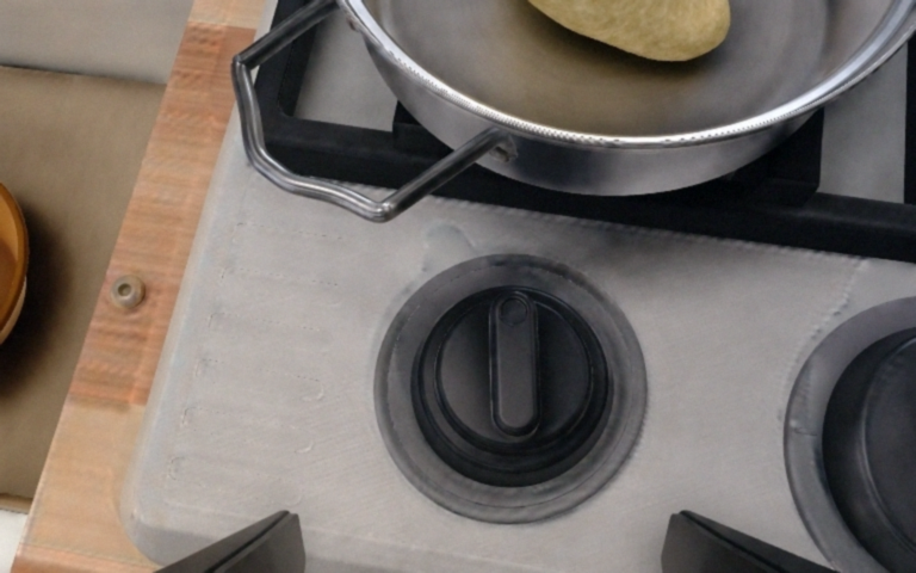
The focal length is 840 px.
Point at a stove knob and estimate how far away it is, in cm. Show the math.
Location: (487, 359)
Edge pixels: (440, 315), (583, 458)
Size in the image = sqrt((583 - 440)**2 + (458 - 315)**2) = 202 px
True size ~ 3.4 cm
Distance from the camera = focal length * true size / size in the image = 840 * 3.4 / 202 = 14.1 cm
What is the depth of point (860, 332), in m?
0.15
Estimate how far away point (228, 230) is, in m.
0.16
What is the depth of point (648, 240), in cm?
16.0
